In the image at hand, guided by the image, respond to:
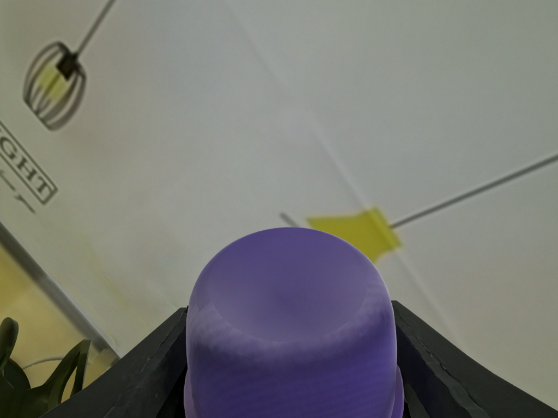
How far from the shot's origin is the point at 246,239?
2.98 inches

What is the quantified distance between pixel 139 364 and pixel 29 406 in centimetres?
14.3

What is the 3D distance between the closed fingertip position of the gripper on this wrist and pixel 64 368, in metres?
0.145

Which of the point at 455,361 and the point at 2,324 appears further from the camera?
the point at 2,324

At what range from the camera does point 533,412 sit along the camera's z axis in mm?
51

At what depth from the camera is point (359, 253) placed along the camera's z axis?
7.1 centimetres

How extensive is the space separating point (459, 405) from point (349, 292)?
23 millimetres

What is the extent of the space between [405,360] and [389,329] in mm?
20

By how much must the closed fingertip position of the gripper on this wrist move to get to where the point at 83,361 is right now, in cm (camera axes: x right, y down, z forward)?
(-9.4, 4.0, 6.8)

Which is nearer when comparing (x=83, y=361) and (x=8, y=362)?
(x=83, y=361)

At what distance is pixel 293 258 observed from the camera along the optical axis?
69 millimetres

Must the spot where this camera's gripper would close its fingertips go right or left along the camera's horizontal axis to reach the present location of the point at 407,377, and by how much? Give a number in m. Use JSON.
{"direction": "right", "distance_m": 0.024}

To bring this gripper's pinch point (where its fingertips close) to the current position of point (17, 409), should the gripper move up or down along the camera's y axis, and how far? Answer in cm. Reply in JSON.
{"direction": "down", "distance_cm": 5.9}

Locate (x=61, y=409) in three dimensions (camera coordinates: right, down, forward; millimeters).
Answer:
(-34, 32, 56)

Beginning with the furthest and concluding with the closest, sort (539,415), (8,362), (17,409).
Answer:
1. (8,362)
2. (17,409)
3. (539,415)

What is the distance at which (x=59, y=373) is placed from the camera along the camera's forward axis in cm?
17.8

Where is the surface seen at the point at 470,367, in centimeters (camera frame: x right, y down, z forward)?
(3.4, 2.8, 6.3)

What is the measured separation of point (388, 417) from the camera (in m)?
0.071

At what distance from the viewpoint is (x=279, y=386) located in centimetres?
5.3

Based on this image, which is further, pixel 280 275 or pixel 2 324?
pixel 2 324

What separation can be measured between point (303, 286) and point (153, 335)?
0.133 feet

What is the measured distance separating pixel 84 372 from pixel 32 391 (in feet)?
0.102

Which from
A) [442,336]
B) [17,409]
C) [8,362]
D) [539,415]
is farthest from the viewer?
[8,362]

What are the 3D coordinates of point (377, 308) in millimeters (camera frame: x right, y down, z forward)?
(17, 17, 61)

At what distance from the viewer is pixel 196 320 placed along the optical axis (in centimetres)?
6.2

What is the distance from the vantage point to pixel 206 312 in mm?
61
